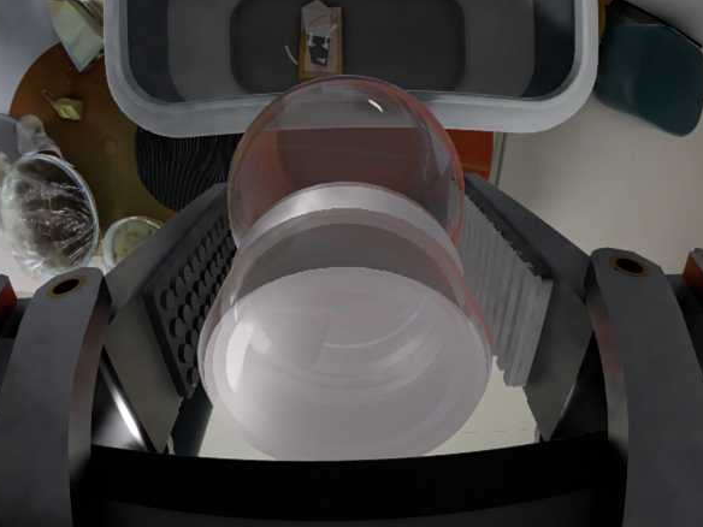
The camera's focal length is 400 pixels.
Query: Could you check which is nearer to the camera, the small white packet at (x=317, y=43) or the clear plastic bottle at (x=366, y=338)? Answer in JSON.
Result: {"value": "clear plastic bottle"}
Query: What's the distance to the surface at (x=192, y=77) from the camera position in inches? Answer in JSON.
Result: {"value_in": 11.6}
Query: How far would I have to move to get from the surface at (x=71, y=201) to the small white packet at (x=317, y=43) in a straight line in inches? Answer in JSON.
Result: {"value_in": 13.4}
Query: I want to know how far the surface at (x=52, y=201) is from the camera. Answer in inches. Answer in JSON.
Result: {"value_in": 15.4}
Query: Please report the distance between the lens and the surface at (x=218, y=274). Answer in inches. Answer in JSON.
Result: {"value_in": 3.2}
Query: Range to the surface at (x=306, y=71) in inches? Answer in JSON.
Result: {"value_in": 15.7}
